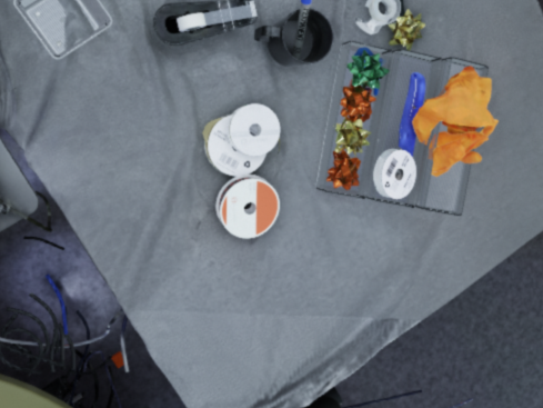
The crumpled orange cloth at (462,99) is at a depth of one thousand one hundred thirty-one millimetres.
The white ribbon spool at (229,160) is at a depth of one thousand one hundred thirty-seven millimetres.
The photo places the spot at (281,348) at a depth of one thousand two hundred eighteen millimetres.
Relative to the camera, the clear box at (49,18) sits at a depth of one thousand forty-nine millimetres.
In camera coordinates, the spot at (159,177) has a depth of one thousand one hundred twenty-six millimetres.
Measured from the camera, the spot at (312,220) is one thousand two hundred thirteen millimetres away.
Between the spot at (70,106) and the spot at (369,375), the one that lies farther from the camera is the spot at (369,375).
